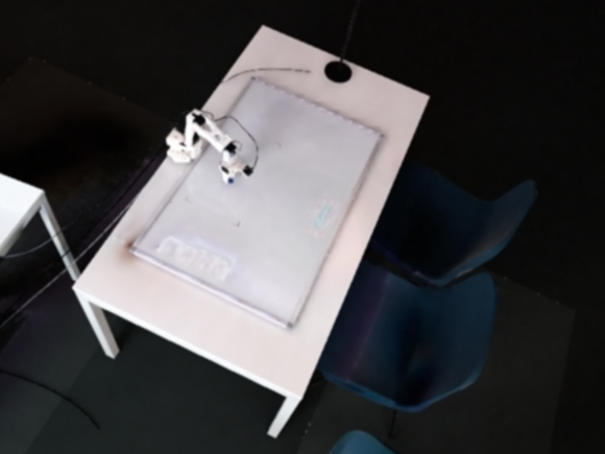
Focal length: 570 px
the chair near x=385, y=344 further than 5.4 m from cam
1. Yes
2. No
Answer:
2.
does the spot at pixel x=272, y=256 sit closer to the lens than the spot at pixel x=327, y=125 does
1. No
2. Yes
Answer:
2.
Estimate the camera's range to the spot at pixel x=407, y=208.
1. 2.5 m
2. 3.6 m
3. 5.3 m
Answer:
1.
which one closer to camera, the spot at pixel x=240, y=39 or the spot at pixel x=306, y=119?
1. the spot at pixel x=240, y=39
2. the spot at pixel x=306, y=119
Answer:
2.
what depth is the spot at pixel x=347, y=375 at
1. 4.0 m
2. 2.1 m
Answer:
2.
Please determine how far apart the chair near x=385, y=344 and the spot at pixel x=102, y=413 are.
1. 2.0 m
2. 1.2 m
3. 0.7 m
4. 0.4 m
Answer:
2.
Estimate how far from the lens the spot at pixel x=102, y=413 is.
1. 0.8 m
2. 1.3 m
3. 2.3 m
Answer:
3.
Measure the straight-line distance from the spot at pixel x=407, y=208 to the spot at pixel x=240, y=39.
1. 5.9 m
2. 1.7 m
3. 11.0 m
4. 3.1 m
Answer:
2.
